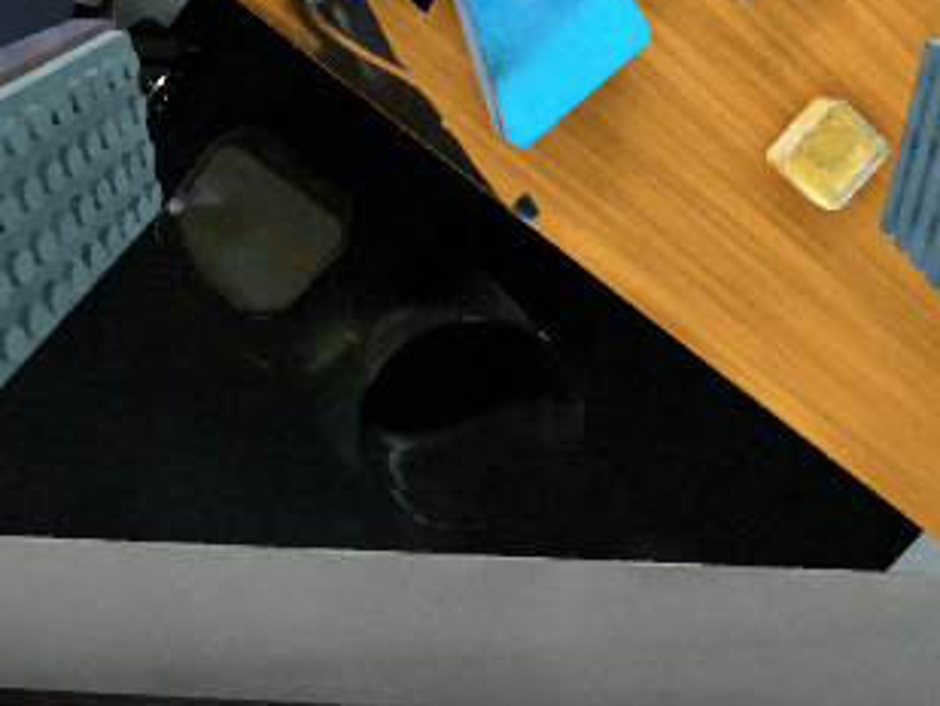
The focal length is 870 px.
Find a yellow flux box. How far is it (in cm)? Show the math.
Position in the image: (822, 156)
Opposite edges: (796, 188), (860, 116)
Apparent span = sqrt((860 - 796)^2 + (188 - 116)^2) = 96 px
Real span: about 5.9 cm
Depth = focal length * real span / apparent span = 870 * 5.9 / 96 = 53.5 cm
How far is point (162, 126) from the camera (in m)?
1.07
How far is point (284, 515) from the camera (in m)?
1.23
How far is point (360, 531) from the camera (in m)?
1.25
